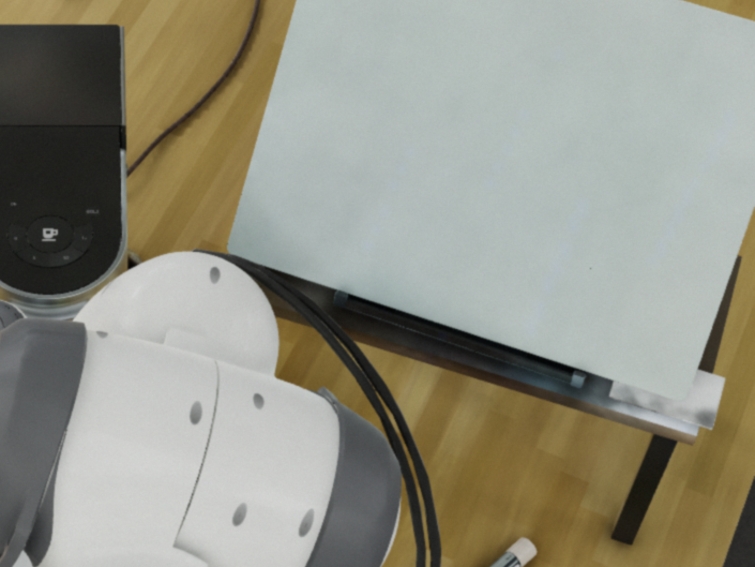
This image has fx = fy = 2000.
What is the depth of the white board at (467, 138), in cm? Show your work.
Real size ≈ 38.3 cm
Opposite edges: (273, 83), (749, 220)
Size in pixels = √((749 − 273)² + (220 − 83)²) = 495 px
Distance = focal length × real size ÷ size in pixels = 2000 × 38.3 ÷ 495 = 154.7 cm
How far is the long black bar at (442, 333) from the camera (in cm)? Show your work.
Real size ≈ 20.7 cm
Opposite edges: (334, 297), (584, 380)
Size in pixels = √((584 − 334)² + (380 − 297)²) = 263 px
Distance = focal length × real size ÷ size in pixels = 2000 × 20.7 ÷ 263 = 157.4 cm
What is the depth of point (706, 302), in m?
1.53
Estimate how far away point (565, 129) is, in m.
1.54
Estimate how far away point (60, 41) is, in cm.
161.3
